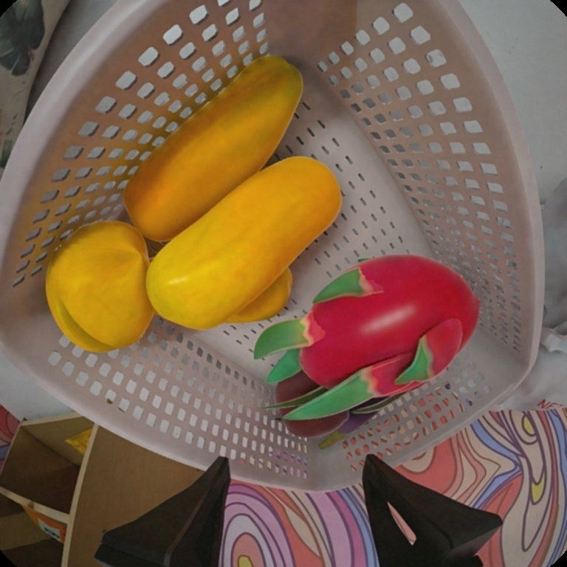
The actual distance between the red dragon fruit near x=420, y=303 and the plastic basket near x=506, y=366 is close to 165 millimetres.
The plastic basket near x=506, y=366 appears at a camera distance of 182 millimetres.
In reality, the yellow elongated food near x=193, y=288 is 45 millimetres wide.
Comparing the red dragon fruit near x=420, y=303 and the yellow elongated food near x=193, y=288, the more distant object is the red dragon fruit.
